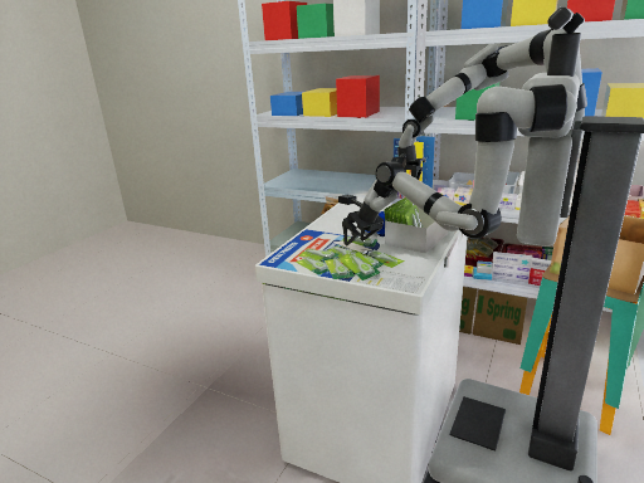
Estimate how far from the lens the box at (357,102) is. Tell me briefly. Answer: The camera is 2.31 metres from the box at (357,102).
Estimate how far from the lens the teal stool at (620,306) is. Tell me briefly. Answer: The camera is 1.59 metres from the teal stool at (620,306).
Estimate how far from the lens point (575,194) is. Tell me briefly. Answer: The camera is 1.13 metres from point (575,194).
Estimate how far from the lens point (258,328) is. Tell me briefly. Answer: The camera is 2.54 metres from point (258,328).
Estimate how far from the lens point (541,288) is. Tell me briefly. Answer: The camera is 1.77 metres from point (541,288).
Estimate how far from the lens point (302,376) is. Tell me briefly. Answer: The camera is 1.47 metres from point (302,376).
Any idea how far the teal stool at (620,306) is from the box at (357,102)? Tell me briefly. Answer: approx 1.45 metres
